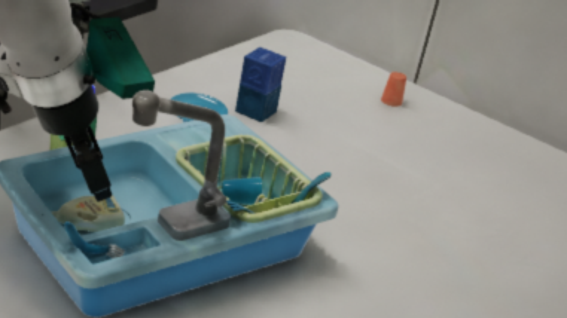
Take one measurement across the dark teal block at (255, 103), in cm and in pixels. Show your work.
Actual size ~ 7.2 cm
Edge pixels: (236, 103), (277, 103)
Size in pixels = 277 - 236 = 41 px
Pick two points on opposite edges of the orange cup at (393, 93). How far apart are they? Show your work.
Actual size ~ 6.0 cm
Edge pixels: (390, 105), (400, 73)
Size in pixels = sqrt((400 - 390)**2 + (105 - 73)**2) = 34 px
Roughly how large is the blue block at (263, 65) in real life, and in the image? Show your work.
Actual size ~ 7.3 cm
Edge pixels: (256, 90), (269, 50)
Size in pixels = sqrt((269 - 256)**2 + (90 - 50)**2) = 42 px
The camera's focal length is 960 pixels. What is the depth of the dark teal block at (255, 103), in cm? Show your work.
Distance from the camera = focal length * actual size / size in pixels = 960 * 7.2 / 41 = 168.6 cm
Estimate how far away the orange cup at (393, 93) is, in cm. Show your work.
Distance from the camera = focal length * actual size / size in pixels = 960 * 6.0 / 34 = 169.4 cm
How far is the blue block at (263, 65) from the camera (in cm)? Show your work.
Distance from the camera = focal length * actual size / size in pixels = 960 * 7.3 / 42 = 166.9 cm
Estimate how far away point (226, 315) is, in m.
1.214
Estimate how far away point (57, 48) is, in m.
1.029
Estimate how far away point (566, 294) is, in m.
1.340
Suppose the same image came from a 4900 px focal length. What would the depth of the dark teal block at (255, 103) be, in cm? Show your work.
Distance from the camera = focal length * actual size / size in pixels = 4900 * 7.2 / 41 = 860.5 cm
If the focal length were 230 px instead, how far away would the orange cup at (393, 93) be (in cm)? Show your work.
Distance from the camera = focal length * actual size / size in pixels = 230 * 6.0 / 34 = 40.6 cm
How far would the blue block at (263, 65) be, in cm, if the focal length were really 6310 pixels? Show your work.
Distance from the camera = focal length * actual size / size in pixels = 6310 * 7.3 / 42 = 1096.7 cm
